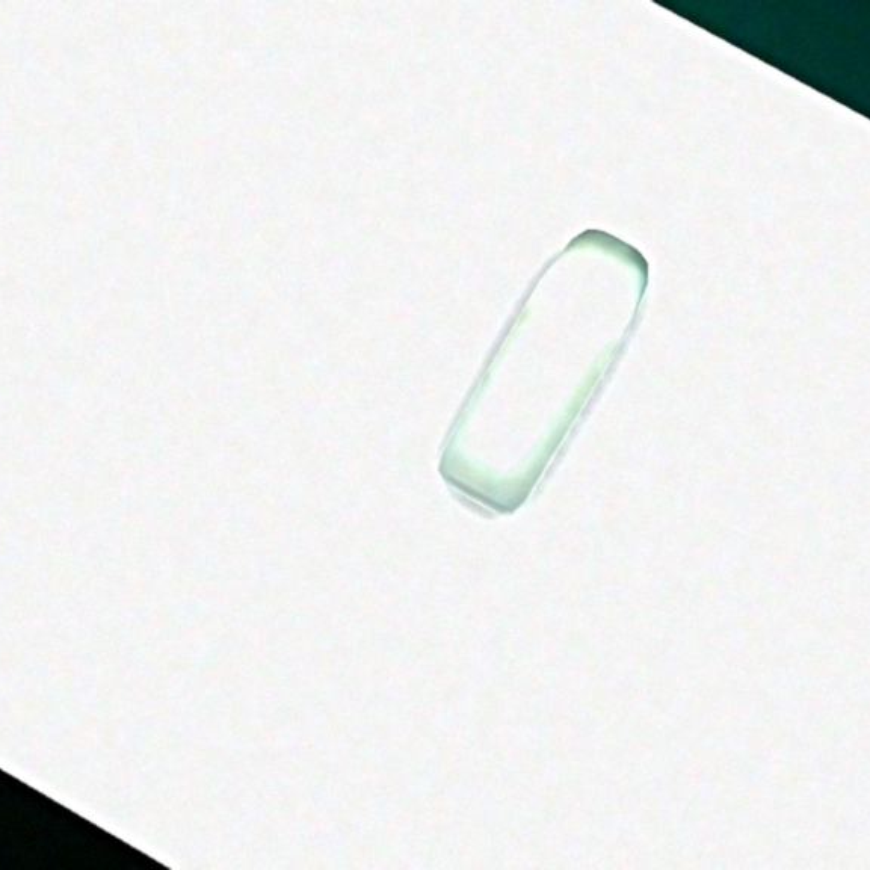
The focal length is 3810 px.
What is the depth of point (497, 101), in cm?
133.0
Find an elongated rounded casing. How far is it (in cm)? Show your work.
Pixel: (558, 388)
Edges: (470, 499), (622, 240)
Size in pixels = sqrt((622 - 470)^2 + (499 - 240)^2) = 300 px
Actual size ≈ 10.3 cm
Depth = focal length * actual size / size in pixels = 3810 * 10.3 / 300 = 130.8 cm
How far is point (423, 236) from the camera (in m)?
1.32
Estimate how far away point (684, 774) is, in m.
1.29
